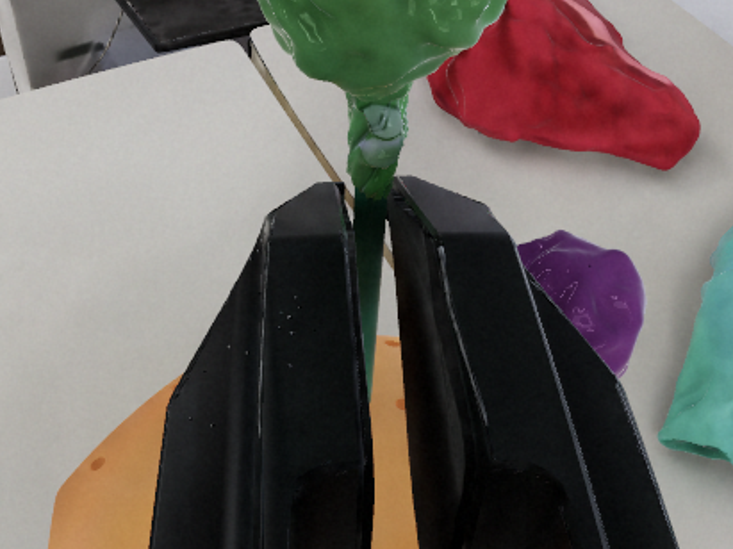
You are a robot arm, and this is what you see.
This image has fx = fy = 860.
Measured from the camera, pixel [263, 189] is 22 inches away.
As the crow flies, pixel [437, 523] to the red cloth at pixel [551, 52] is 22 inches.
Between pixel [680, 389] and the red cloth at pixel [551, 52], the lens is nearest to pixel [680, 389].
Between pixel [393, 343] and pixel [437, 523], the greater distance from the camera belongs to pixel [393, 343].
